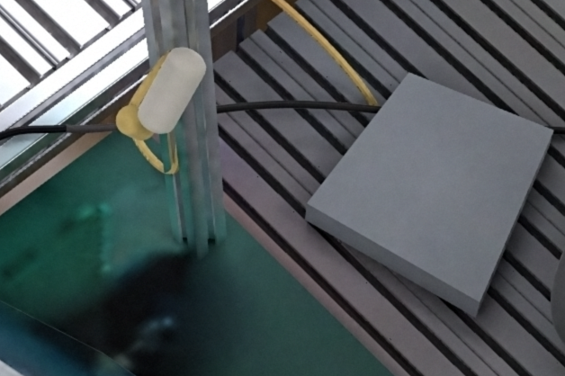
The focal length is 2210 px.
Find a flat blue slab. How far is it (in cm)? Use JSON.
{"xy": [70, 368], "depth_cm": 160.9}
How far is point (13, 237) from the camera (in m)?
1.662
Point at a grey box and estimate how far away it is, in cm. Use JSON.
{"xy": [434, 145], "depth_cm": 166.5}
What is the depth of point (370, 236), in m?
1.632
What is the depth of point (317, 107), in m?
1.680
